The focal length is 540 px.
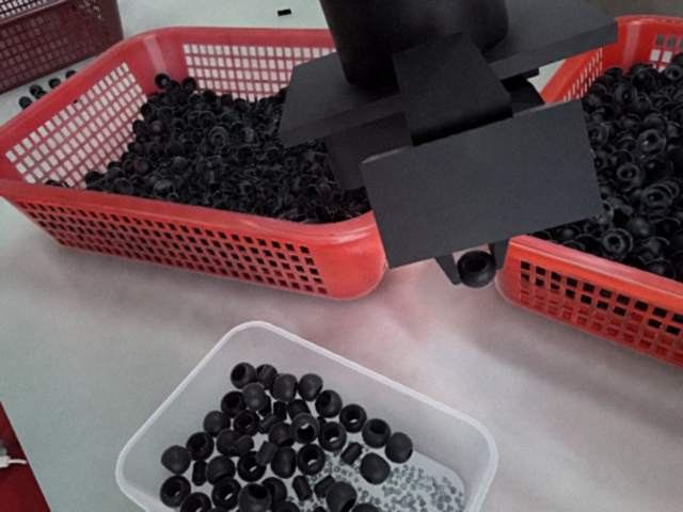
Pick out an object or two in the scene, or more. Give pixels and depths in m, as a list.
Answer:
- red basket (596,323): 0.364 m
- black ring (475,270): 0.246 m

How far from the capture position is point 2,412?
66.0 cm

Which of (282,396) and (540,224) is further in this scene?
(282,396)

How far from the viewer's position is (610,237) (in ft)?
1.085

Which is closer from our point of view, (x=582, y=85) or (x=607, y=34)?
(x=607, y=34)

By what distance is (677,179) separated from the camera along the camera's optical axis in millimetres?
357

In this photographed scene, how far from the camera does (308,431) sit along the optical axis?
0.323 meters

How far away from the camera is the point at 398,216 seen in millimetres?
106

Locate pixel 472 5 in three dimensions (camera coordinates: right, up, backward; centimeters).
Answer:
(3.7, 7.2, -15.3)

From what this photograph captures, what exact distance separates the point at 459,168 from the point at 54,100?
533mm

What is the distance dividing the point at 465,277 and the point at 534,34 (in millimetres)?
106

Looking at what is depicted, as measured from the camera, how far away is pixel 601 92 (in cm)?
46.0

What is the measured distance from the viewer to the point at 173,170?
50.0cm

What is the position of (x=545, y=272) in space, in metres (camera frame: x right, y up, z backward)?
(0.126, -0.010, -0.330)

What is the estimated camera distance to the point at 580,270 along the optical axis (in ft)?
0.948

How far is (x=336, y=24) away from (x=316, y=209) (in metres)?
0.180

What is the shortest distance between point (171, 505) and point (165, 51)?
500 mm

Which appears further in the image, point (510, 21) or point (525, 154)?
point (510, 21)
